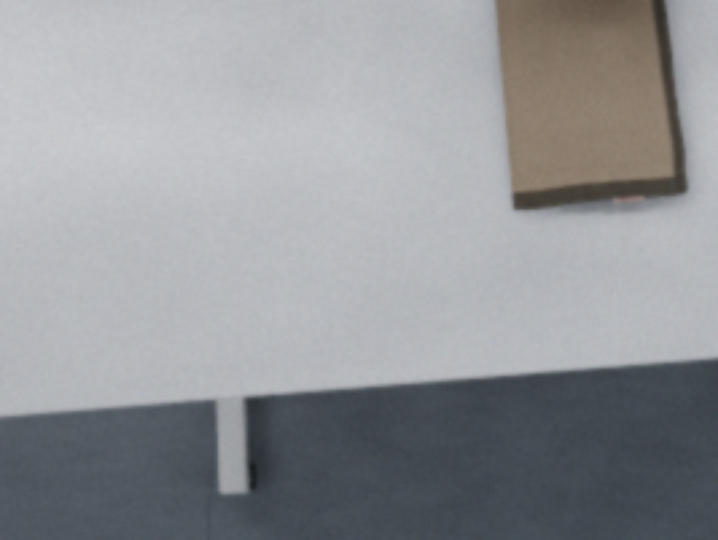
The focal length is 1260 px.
Can you tell me which is farther away, point (501,415) or the brown towel at (566,36)? point (501,415)
What's the distance between point (404,151) and the brown towel at (566,36) in cm? Round it. Leave out the unit. 20
distance from camera to point (708,503) in cm? Round it. Leave out the unit. 188
What's the straight distance from point (501,415) over to point (135,390) in cm? Round it. Leave out the unit. 86
Estimate the camera's range to point (135,390). (in cm) Round it. Leave out the unit. 123
Judge whether point (469,227) lies more than 60 cm away from the camera. Yes.
What distance separates point (404,151) from the camera in cm? Round it. Leave out the unit. 126
I need to know: is point (240,65) over 67 cm from the camera? Yes.
